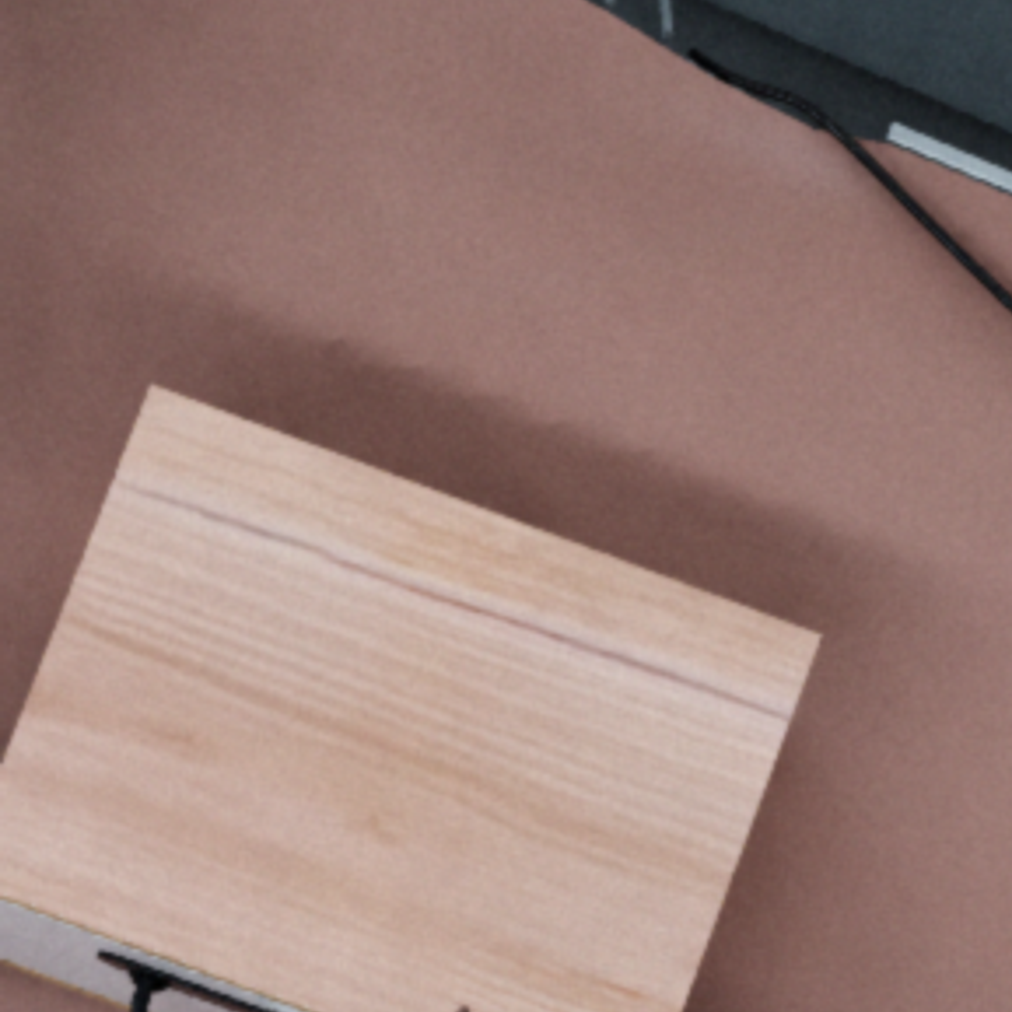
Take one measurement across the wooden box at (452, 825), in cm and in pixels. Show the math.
Actual size: about 34.3 cm
Edges: (39, 671), (714, 923)
Apparent size = sqrt((714 - 39)^2 + (923 - 671)^2) = 721 px
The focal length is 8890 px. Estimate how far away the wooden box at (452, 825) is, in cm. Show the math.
Distance = focal length * actual size / apparent size = 8890 * 34.3 / 721 = 422.9 cm
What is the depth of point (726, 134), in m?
4.527
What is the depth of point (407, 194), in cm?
450.6
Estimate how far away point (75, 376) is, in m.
4.468
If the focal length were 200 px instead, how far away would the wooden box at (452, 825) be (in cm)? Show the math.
Distance = focal length * actual size / apparent size = 200 * 34.3 / 721 = 9.5 cm
